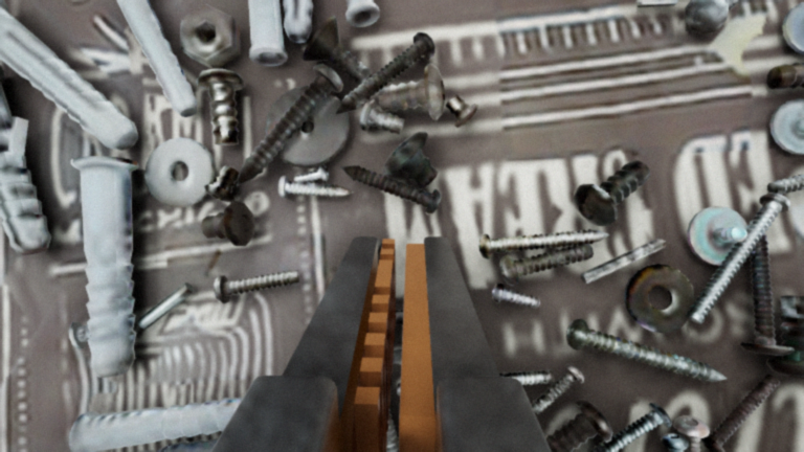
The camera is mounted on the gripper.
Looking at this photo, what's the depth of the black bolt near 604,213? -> 7.4 cm
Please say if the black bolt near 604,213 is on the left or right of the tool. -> right
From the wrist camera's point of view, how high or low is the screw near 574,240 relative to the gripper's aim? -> up 0.4 cm
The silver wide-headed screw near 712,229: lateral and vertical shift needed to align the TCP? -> right 5.8 cm, up 0.6 cm
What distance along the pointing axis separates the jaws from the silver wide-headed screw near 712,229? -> 1.0 cm
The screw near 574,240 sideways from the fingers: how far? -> right 3.2 cm
